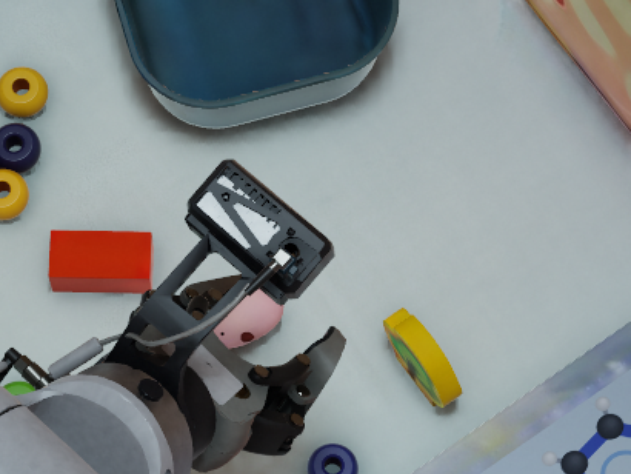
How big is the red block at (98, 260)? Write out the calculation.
Real span ≈ 6.1 cm
Edges: (49, 260), (153, 262)
Span in pixels = √((153 - 49)² + (262 - 260)²) = 104 px
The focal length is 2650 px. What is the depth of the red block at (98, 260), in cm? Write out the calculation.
Depth = focal length × real span / span in pixels = 2650 × 6.1 / 104 = 155.4 cm
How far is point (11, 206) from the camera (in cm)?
157.6
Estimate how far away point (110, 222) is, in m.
1.591
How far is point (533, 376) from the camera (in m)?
1.557
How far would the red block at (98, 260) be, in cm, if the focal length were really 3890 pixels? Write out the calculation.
Depth = focal length × real span / span in pixels = 3890 × 6.1 / 104 = 228.2 cm
